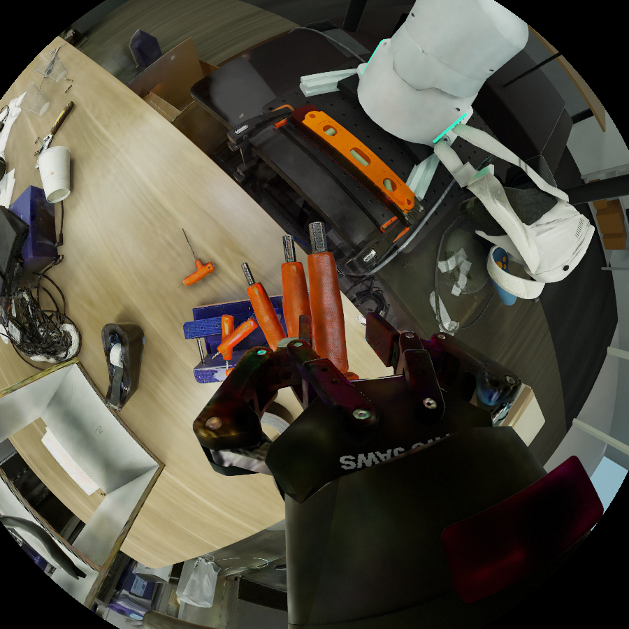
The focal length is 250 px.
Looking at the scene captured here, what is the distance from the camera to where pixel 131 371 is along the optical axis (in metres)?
0.352

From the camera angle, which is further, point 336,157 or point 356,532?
point 336,157

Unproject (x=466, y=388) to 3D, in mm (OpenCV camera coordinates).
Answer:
(81, 39, 114)

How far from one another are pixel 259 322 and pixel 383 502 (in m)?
0.196

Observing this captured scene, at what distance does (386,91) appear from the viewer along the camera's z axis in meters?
0.214

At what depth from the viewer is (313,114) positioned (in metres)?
0.268

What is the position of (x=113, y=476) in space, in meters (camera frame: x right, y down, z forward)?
(-0.497, 0.417, 0.395)

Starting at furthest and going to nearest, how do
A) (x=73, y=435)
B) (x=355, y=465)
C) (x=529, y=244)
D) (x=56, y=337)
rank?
(x=73, y=435) > (x=56, y=337) > (x=529, y=244) > (x=355, y=465)

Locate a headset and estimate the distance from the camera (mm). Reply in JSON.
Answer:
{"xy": [512, 217], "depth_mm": 192}

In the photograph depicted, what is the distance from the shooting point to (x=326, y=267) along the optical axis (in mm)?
173

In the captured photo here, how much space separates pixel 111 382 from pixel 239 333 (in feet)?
1.012

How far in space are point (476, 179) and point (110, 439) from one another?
0.770 m

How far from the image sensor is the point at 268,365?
11.6 cm

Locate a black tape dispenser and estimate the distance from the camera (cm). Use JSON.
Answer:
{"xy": [119, 355], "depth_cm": 32.7}

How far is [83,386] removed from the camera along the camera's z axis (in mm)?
361

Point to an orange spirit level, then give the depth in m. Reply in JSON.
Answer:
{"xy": [316, 121], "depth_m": 0.269}

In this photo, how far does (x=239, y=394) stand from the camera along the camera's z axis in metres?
0.089

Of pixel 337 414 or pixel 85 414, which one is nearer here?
pixel 337 414

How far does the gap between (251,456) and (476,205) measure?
311 millimetres

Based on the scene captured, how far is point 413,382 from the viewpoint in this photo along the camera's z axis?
0.287 ft

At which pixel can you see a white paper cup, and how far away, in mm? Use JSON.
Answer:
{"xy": [58, 161], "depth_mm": 251}

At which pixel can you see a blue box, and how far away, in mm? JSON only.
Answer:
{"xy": [45, 251], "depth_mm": 290}
